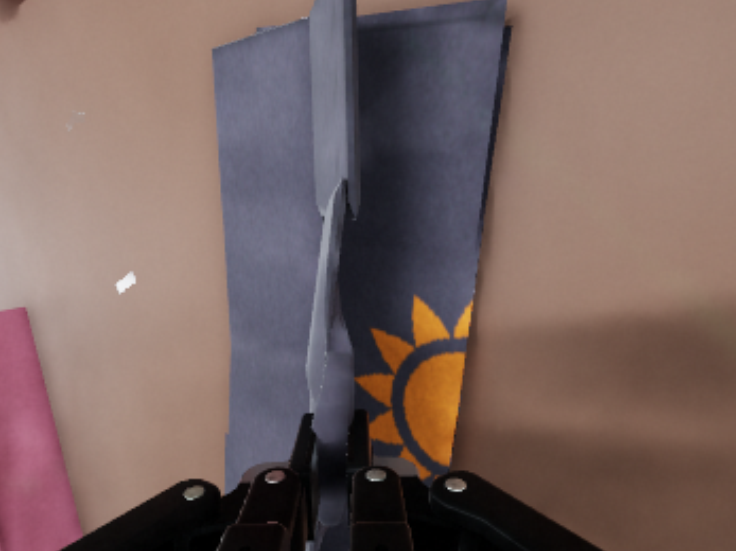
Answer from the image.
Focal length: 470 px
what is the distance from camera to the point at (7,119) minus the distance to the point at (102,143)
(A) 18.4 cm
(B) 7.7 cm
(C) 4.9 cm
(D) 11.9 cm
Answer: B
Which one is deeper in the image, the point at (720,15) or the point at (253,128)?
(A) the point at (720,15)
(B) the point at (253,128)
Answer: B
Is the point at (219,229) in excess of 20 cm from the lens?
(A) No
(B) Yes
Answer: B
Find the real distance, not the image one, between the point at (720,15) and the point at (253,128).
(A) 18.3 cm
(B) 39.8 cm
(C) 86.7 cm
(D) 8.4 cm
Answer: A
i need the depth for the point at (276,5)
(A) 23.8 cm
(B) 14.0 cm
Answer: A
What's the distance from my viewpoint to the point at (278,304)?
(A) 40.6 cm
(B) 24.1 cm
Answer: B
